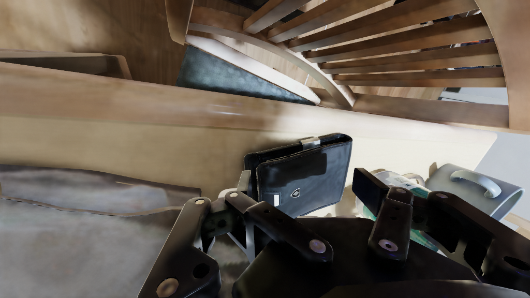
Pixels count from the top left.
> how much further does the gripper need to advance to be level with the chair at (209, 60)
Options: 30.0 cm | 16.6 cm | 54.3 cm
30.0 cm
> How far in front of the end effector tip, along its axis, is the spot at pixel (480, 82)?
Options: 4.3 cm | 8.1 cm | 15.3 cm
8.1 cm
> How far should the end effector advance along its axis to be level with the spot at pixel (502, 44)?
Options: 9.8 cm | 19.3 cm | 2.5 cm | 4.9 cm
2.5 cm
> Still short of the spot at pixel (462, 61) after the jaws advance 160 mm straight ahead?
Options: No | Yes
No
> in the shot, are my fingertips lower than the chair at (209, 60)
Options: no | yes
yes
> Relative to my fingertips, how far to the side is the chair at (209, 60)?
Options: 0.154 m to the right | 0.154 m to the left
0.154 m to the left
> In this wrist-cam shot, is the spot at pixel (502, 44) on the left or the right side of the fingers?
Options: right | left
right
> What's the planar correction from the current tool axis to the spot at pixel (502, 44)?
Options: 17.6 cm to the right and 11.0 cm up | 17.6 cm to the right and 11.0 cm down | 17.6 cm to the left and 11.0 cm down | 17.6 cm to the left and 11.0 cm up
17.6 cm to the right and 11.0 cm up
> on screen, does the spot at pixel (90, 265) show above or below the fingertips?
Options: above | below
below
